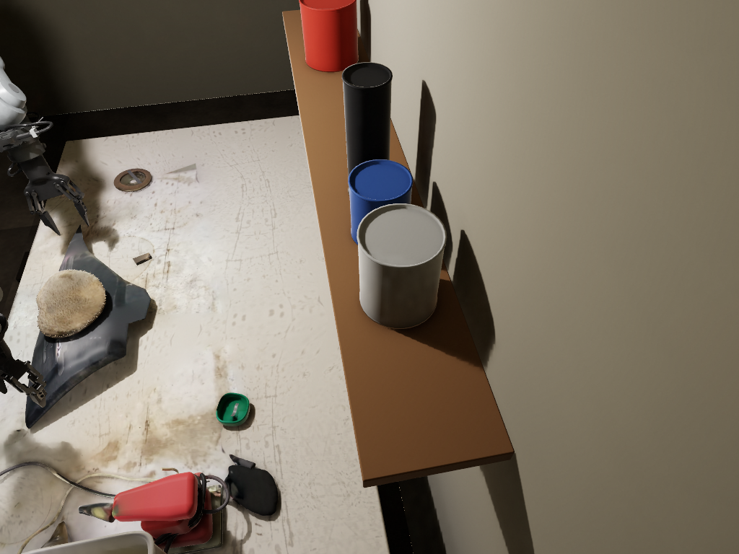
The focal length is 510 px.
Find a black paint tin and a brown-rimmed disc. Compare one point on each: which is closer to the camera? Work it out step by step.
Black paint tin: at (369, 115), depth ≈ 65.3 cm
Brown-rimmed disc: at (125, 186), depth ≈ 143.2 cm
Comparison: 65.3 < 143.2
Answer: black paint tin
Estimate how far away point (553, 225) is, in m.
0.374
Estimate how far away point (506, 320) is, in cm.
49.8
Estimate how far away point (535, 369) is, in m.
0.446
